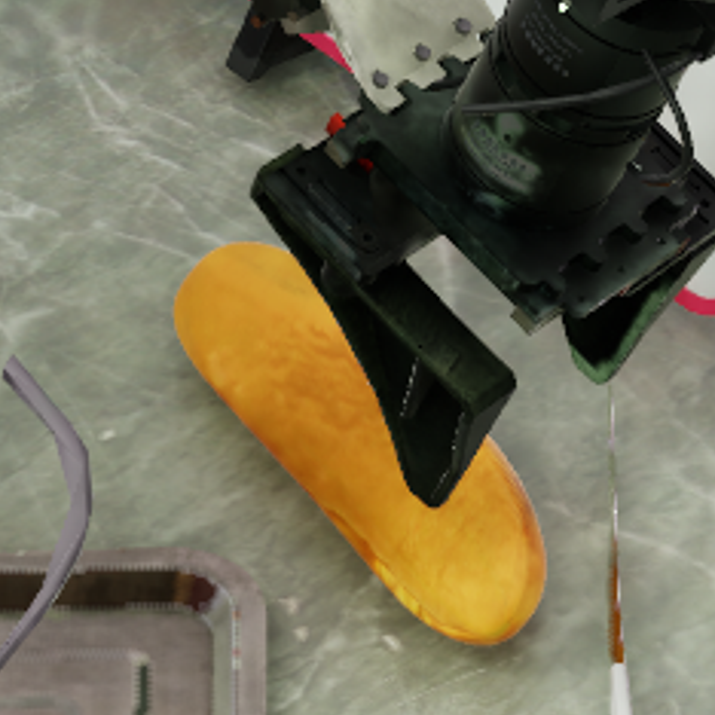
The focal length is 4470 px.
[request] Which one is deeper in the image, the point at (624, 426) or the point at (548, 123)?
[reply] The point at (624, 426).
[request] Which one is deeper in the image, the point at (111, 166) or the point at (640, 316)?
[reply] The point at (111, 166).
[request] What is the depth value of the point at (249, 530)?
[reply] About 5.2 ft.
